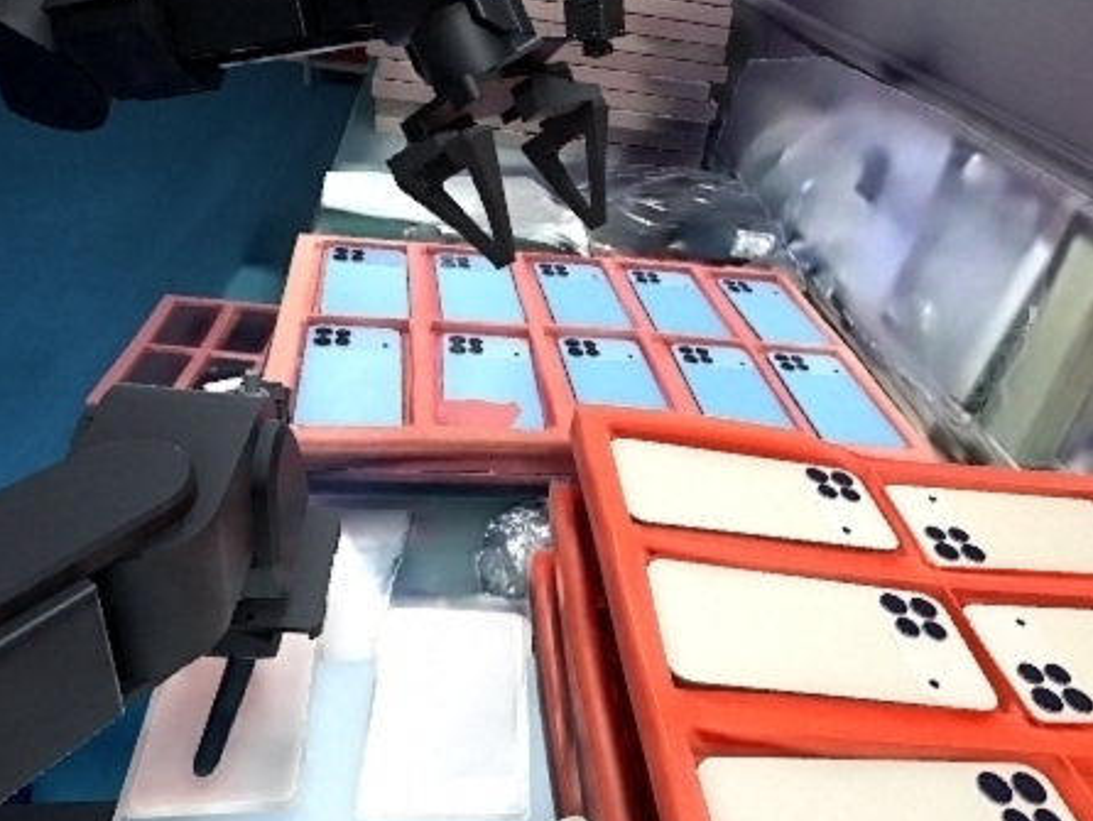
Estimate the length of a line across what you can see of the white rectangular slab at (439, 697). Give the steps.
Physical size ≈ 7.0 cm
Endpoints: (392, 697), (517, 697)
Apparent size = 517 - 392 = 125 px
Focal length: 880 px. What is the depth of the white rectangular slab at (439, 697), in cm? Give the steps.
Distance from the camera = focal length × physical size / apparent size = 880 × 7.0 / 125 = 49.3 cm
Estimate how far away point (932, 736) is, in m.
0.378
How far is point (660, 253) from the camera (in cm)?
110.7
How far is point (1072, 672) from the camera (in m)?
0.444
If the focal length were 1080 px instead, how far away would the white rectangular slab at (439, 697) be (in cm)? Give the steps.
Distance from the camera = focal length × physical size / apparent size = 1080 × 7.0 / 125 = 60.5 cm
